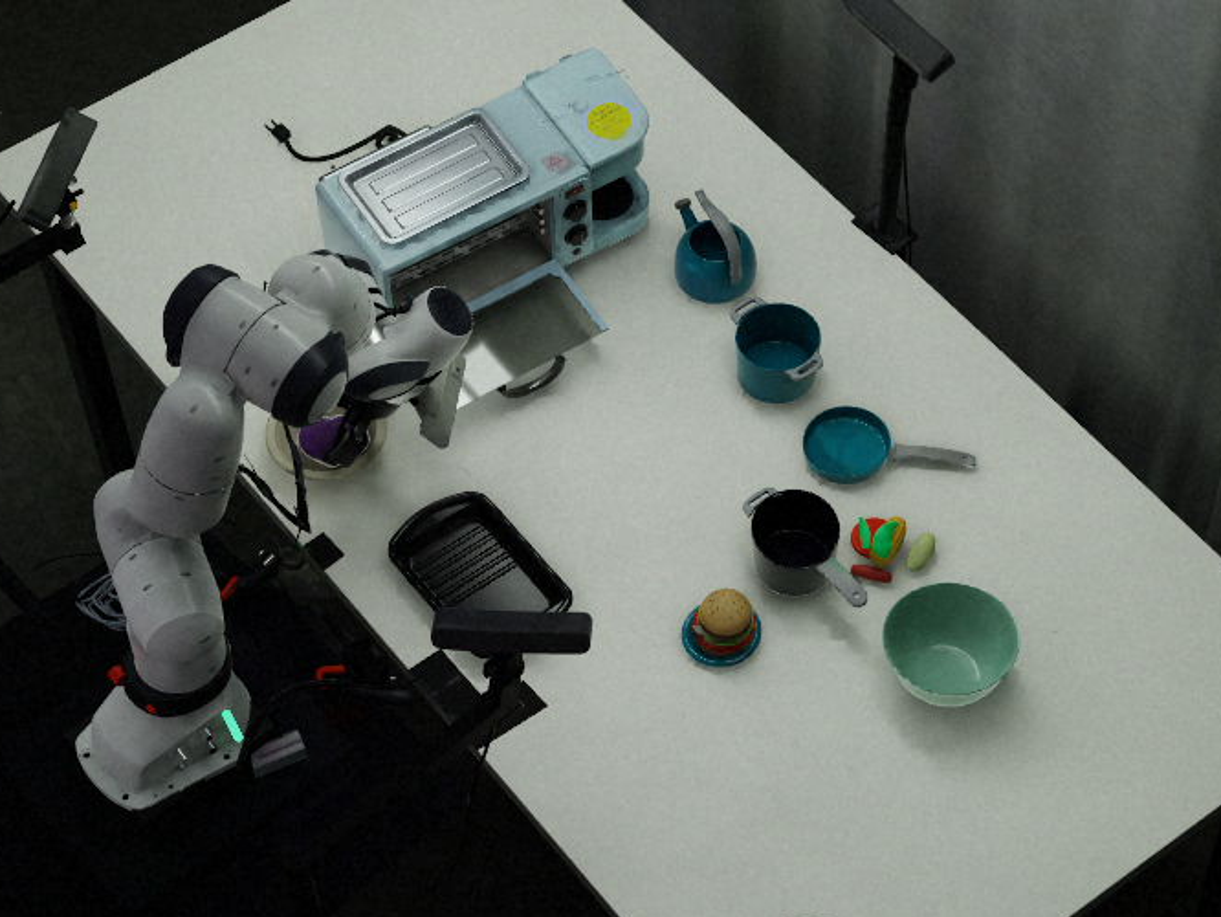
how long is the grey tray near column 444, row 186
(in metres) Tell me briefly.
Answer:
Around 0.23 metres, longest side.
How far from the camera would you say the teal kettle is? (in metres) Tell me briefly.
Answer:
Estimated at 4.14 metres.
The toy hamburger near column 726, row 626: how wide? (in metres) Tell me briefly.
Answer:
Approximately 0.08 metres.
